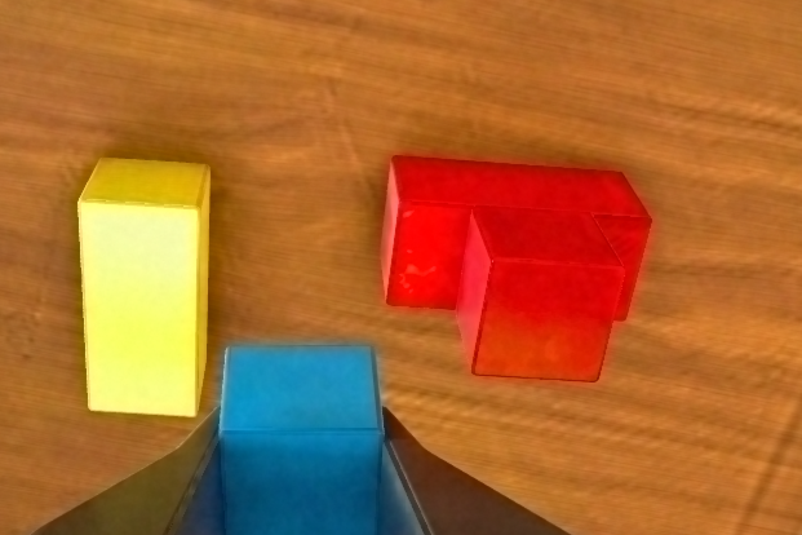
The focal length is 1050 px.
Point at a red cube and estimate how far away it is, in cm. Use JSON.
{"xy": [566, 272], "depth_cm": 22.4}
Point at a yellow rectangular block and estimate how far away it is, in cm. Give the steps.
Pixel: (149, 297)
Edge pixels: (139, 413), (144, 160)
Apparent size = √((144 - 139)² + (413 - 160)²) = 253 px
Physical size ≈ 6.6 cm
Distance from the camera = focal length × physical size / apparent size = 1050 × 6.6 / 253 = 27.4 cm
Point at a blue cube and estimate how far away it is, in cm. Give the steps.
Pixel: (315, 405)
Edge pixels: (219, 449), (382, 449)
Apparent size = 382 - 219 = 163 px
Physical size ≈ 2.8 cm
Distance from the camera = focal length × physical size / apparent size = 1050 × 2.8 / 163 = 18.0 cm
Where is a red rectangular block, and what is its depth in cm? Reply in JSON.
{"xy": [425, 230], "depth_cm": 25.2}
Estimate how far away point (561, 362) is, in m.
0.236
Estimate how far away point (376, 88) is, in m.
0.265
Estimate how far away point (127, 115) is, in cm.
26.9
